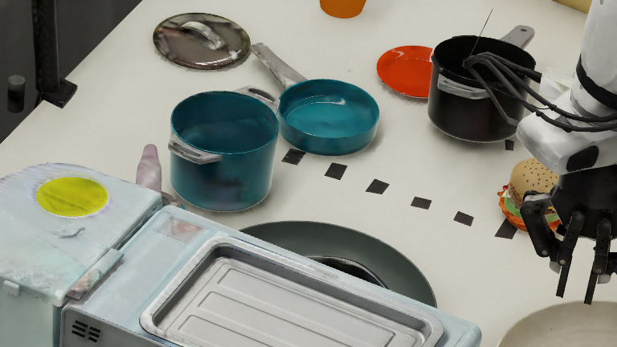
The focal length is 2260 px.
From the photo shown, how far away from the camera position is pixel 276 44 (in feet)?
8.591

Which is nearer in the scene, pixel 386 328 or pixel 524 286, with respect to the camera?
pixel 386 328

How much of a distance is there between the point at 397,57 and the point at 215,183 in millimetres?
378

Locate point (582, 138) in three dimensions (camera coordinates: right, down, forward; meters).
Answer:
(0.237, -0.030, 1.962)

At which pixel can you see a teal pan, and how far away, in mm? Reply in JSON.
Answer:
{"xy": [352, 119], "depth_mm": 2509}

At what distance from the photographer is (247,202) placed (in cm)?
235.3

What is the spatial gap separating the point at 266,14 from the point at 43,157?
0.389 meters

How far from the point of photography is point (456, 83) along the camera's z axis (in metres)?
2.440

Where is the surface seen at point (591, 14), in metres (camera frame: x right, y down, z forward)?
(0.243, -0.137, 1.939)

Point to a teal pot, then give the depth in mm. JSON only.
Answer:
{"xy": [230, 160], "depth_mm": 2309}

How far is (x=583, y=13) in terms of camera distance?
274.0 centimetres

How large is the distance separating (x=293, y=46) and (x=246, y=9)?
9.1 cm

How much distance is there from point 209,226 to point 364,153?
0.484 metres

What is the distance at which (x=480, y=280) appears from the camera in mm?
2311

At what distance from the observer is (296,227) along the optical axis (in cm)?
230.1

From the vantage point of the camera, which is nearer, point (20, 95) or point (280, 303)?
point (280, 303)

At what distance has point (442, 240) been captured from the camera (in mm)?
2358

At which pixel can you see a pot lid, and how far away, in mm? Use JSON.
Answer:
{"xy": [194, 42], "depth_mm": 2585}

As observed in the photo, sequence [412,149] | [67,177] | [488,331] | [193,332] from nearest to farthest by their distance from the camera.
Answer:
1. [193,332]
2. [67,177]
3. [488,331]
4. [412,149]

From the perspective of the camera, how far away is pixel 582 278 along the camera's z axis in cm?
233.1
